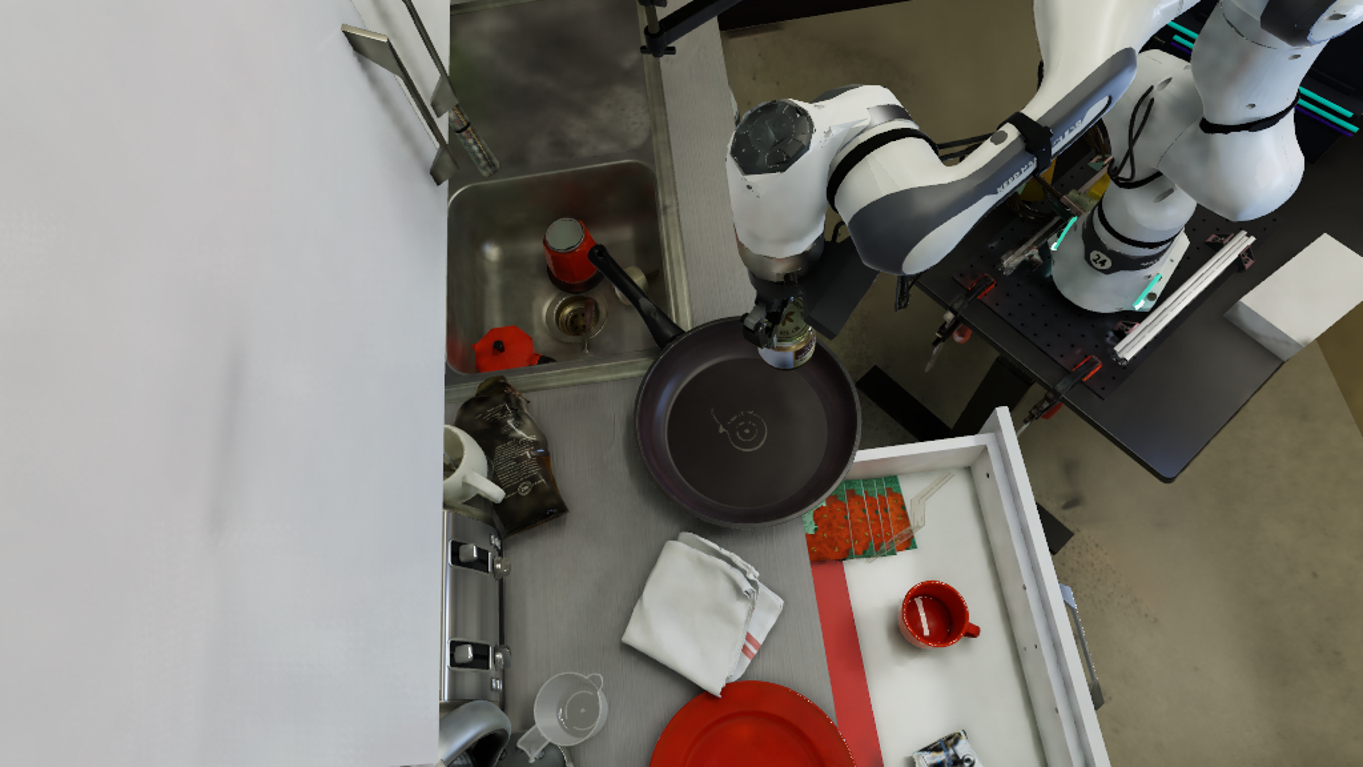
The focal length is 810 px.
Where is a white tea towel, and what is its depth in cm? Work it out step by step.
Position in the image: (720, 602)
Edge pixels: (647, 579), (761, 645)
Span in pixels = √((761 − 647)² + (645 − 579)²) = 132 px
Actual span ≈ 17.0 cm
Distance = focal length × actual span ÷ span in pixels = 810 × 17.0 ÷ 132 = 104.3 cm
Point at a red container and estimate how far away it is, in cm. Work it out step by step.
Position in the image: (566, 261)
Edge pixels: (563, 217), (579, 292)
Span in pixels = √((579 − 563)² + (292 − 217)²) = 77 px
Actual span ≈ 14.1 cm
Distance = focal length × actual span ÷ span in pixels = 810 × 14.1 ÷ 77 = 148.3 cm
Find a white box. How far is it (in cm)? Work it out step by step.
Position in the image: (1329, 296)
Edge pixels: (1253, 338), (1358, 254)
Span in pixels = √((1358 − 1253)² + (338 − 254)²) = 134 px
Actual span ≈ 20.1 cm
Distance = focal length × actual span ÷ span in pixels = 810 × 20.1 ÷ 134 = 121.5 cm
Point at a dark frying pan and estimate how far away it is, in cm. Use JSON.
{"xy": [766, 433], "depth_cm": 116.7}
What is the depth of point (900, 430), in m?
2.120
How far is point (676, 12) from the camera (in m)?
1.003
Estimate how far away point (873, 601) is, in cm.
123.9
